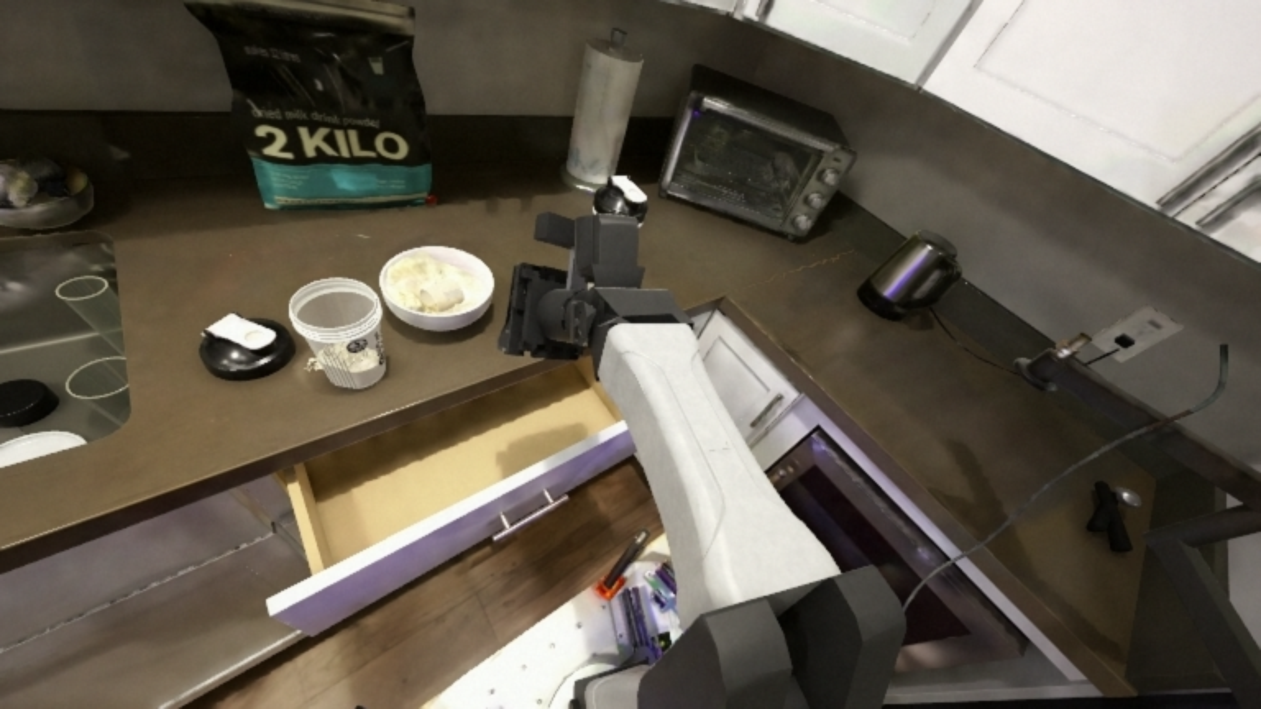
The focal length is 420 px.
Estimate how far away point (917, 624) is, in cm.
85.2
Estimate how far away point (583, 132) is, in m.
0.99
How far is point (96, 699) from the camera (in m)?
0.68
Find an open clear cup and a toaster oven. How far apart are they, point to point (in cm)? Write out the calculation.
Open clear cup: pixel (342, 324), depth ≈ 57.4 cm
Toaster oven: pixel (721, 155), depth ≈ 106.7 cm
Offset in the image plane ≈ 78.5 cm
Depth offset = 106.7 - 57.4 = 49.3 cm
Total distance = √(offset in the image plane² + depth offset²) = √(78.5² + 49.3²) = 92.7 cm
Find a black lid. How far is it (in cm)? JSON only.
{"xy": [32, 399], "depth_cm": 60.5}
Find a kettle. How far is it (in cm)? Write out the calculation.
Location: (918, 255)
Edges: (898, 249), (944, 295)
Apparent span = √((944 - 898)² + (295 - 249)²) = 65 px
Physical span ≈ 15.0 cm
Depth = focal length · physical span / apparent span = 420 · 15.0 / 65 = 96.9 cm
